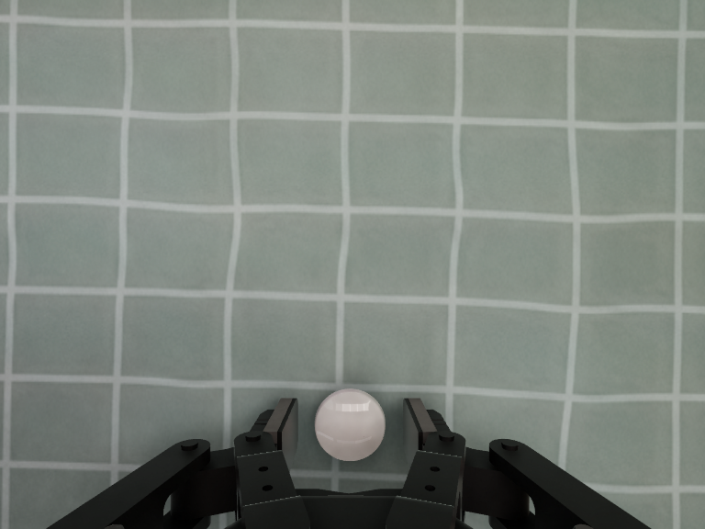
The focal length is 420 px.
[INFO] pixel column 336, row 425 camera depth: 168 mm.
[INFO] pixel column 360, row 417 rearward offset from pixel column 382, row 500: 67 mm.
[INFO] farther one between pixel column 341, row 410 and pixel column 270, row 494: Pixel column 341, row 410.
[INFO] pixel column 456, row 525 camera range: 93 mm.
